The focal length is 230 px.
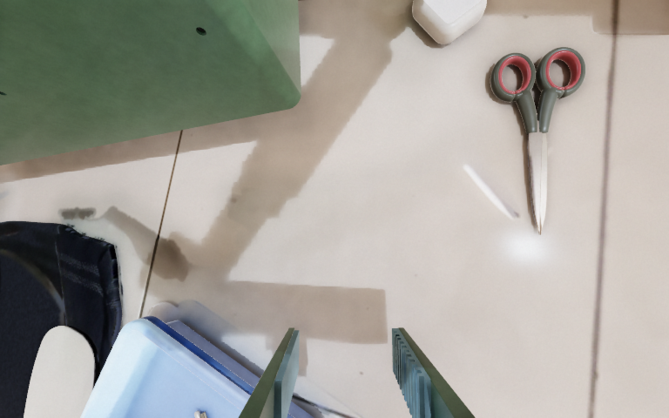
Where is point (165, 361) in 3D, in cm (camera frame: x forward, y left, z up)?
(22.6, 16.7, -15.1)

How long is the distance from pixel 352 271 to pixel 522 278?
133mm

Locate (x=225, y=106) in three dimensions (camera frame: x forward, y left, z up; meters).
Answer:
(0.176, 0.084, 0.079)

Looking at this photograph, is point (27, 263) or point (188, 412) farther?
point (27, 263)

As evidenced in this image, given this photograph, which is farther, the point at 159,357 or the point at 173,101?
the point at 159,357

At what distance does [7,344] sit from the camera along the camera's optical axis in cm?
28.9

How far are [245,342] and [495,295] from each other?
0.745 feet

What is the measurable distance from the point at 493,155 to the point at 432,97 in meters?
0.074

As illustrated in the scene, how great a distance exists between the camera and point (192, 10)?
0.103 meters

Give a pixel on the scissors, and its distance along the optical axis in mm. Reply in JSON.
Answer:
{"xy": [539, 165], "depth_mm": 179}

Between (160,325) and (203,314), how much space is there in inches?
1.49

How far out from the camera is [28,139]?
0.210m

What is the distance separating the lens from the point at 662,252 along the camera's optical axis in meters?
0.160

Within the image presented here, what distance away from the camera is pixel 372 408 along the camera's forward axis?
0.191 meters

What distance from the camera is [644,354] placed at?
156mm

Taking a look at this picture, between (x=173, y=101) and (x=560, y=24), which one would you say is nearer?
(x=173, y=101)

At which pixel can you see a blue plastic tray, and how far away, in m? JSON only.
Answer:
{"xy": [175, 327], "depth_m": 0.227}

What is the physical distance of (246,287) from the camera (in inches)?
9.08

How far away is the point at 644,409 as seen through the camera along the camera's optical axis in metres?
0.153
